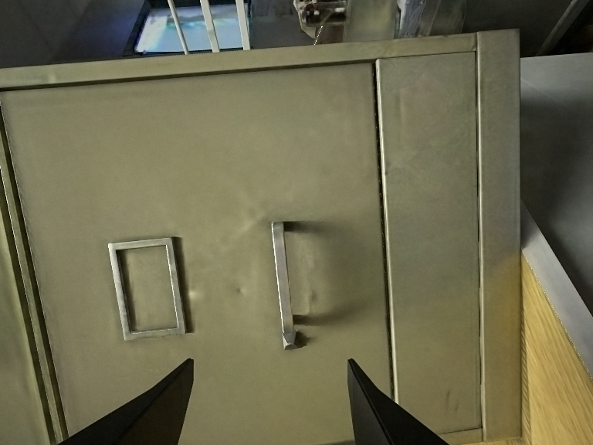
The photo places the point at column 540, row 352 at a depth of 10 inches.
The segment joining the point at column 160, row 317 and the point at column 540, row 352 has a length of 13 inches.
The photo places the point at column 524, row 221 at a depth of 11 inches.
Relative to the camera, the point at column 153, row 317 sits at a depth of 11 inches.
The z-distance from the camera to the point at column 227, row 314 is 11 inches.
Of the point at column 354, row 402 and the point at column 373, row 52, the more distant from the viewpoint is the point at column 373, row 52.
The depth of the point at column 160, row 317 is 11 inches.
